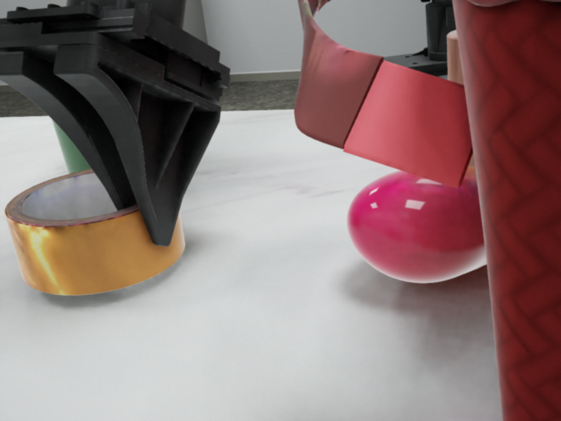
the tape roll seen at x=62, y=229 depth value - 34.6 cm
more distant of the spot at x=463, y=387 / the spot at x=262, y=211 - the spot at x=262, y=211
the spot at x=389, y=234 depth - 30.9 cm
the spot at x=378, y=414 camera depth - 26.4 cm
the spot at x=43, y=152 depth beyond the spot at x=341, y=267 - 27.5 cm
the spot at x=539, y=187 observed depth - 15.0 cm
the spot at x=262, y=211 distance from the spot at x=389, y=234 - 16.2 cm
